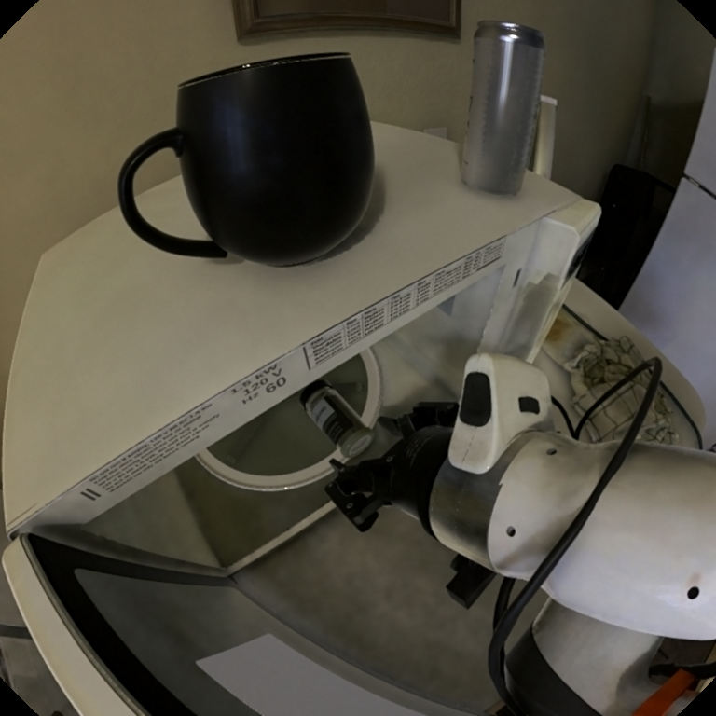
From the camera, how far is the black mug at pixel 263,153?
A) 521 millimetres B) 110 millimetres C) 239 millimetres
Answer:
B
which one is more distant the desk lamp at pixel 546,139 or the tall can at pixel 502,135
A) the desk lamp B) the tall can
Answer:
A
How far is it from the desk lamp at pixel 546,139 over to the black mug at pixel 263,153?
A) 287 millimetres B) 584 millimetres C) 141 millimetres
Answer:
B
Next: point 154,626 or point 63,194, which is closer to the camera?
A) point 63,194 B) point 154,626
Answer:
B
